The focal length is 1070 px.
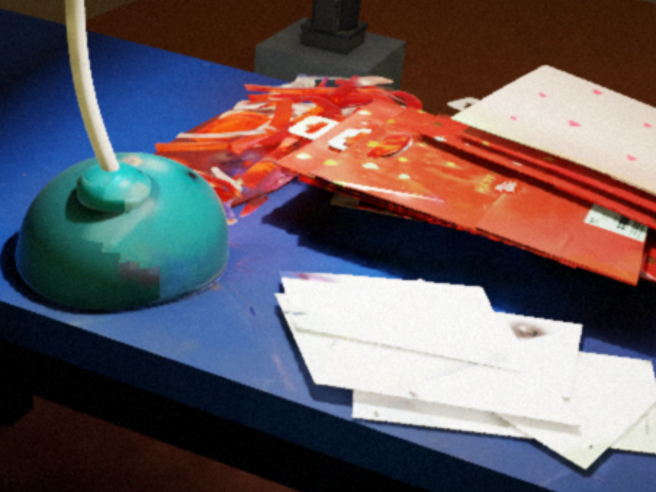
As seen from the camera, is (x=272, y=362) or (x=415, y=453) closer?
(x=415, y=453)

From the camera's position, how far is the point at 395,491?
2.298 ft

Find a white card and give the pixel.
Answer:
(462, 314)

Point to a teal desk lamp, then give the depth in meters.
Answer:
[163,234], 0.739 meters

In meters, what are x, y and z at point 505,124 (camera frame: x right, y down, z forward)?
(0.149, -0.102, 0.897)

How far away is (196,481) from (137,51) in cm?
50.8

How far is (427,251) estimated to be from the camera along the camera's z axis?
0.863 m

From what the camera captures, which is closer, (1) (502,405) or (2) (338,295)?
(1) (502,405)

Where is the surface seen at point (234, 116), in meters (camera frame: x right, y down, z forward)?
(-0.085, -0.117, 0.979)

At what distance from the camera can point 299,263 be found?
827 millimetres

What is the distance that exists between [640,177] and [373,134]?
22.1 cm

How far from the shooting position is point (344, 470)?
71.0 centimetres

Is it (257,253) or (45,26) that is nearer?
(257,253)

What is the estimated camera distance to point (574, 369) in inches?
28.38

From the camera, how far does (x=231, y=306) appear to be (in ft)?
2.504

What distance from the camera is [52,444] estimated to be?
132.3 cm

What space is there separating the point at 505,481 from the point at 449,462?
36 millimetres

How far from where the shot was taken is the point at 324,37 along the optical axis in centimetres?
127.1

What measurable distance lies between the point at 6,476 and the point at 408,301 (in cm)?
70.0
